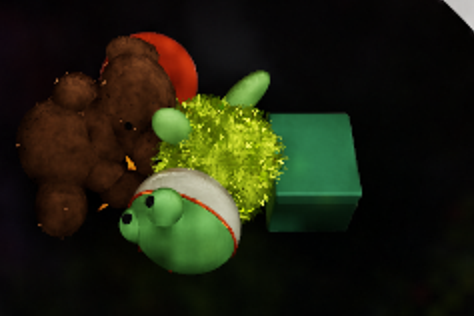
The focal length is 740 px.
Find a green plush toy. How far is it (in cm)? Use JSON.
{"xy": [175, 229], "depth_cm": 20.2}
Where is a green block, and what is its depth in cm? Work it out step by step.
Pixel: (329, 147)
Edges: (314, 114), (314, 231)
Apparent size = 231 - 114 = 117 px
True size ≈ 3.8 cm
Depth = focal length × true size / apparent size = 740 × 3.8 / 117 = 24.0 cm
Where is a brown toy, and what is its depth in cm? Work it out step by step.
Pixel: (85, 137)
Edges: (24, 171), (175, 95)
Apparent size = √((175 - 24)² + (171 - 95)²) = 169 px
True size ≈ 5.3 cm
Depth = focal length × true size / apparent size = 740 × 5.3 / 169 = 23.2 cm
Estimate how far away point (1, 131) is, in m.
0.237
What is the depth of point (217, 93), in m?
0.273
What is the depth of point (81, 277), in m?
0.231
